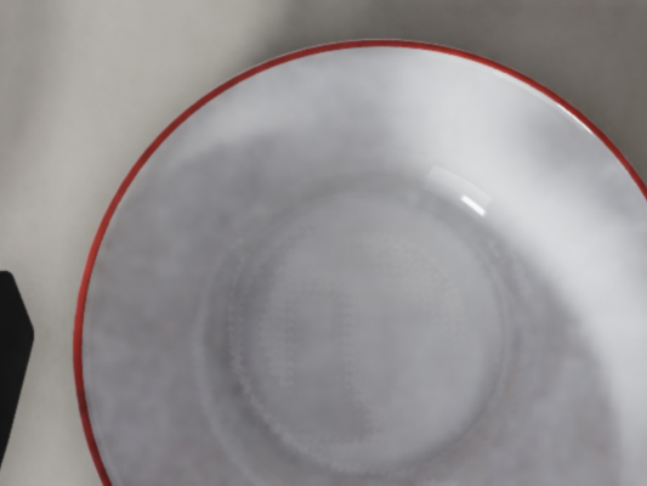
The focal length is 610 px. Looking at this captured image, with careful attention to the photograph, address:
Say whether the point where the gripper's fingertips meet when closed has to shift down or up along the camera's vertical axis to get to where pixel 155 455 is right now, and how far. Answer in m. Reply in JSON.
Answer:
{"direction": "down", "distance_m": 0.023}

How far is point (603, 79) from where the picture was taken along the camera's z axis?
125mm

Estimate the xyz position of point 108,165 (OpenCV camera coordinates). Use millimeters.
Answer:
(-43, -15, 120)

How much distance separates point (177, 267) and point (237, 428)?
3.0 cm

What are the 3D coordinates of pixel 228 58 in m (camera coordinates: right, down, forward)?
(-0.019, -0.037, 0.123)

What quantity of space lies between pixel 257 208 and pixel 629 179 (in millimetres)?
60

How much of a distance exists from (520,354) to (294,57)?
6.6 cm

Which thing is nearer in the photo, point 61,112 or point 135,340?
point 135,340

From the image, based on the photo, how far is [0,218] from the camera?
118mm

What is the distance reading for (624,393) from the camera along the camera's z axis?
0.093m

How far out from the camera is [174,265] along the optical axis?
102mm

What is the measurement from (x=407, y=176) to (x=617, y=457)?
0.056 metres

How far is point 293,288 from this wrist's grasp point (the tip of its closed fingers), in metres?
0.019

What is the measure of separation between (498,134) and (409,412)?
5.1cm

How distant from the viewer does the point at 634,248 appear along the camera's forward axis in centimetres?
9.1

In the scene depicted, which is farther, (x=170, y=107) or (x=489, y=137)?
(x=170, y=107)

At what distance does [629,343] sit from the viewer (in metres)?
0.094

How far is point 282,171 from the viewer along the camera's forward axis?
109 millimetres

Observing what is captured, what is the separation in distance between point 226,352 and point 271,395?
11mm

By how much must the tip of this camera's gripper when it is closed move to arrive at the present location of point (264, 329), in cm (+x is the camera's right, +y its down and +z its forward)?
(-1.3, 0.7, 1.6)

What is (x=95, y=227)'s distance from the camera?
118mm

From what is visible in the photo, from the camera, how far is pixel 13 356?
0.298 ft

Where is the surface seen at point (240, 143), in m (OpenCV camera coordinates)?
(-0.013, -0.016, 0.099)

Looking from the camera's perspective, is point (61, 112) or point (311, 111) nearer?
point (311, 111)

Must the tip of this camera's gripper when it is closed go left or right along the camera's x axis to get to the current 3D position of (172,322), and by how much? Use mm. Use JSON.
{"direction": "left", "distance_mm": 28}
